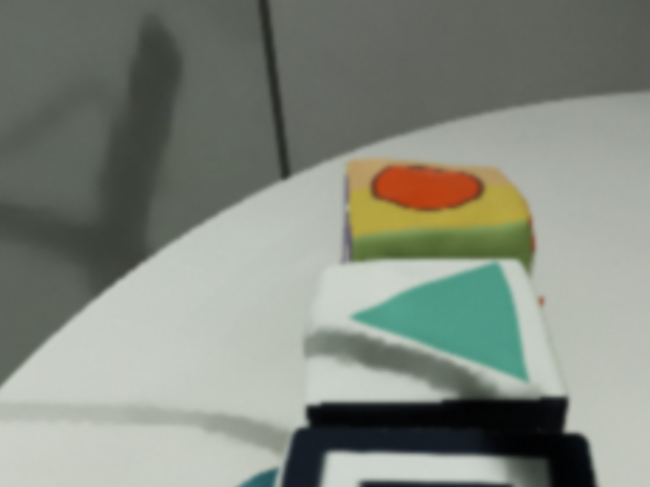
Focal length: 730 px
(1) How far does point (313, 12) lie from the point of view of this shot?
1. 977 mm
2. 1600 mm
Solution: 1
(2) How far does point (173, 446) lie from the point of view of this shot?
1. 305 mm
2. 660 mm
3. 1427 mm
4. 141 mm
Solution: 1
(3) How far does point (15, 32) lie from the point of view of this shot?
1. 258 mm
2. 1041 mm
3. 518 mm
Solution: 2
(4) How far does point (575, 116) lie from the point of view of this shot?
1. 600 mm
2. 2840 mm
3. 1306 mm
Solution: 1
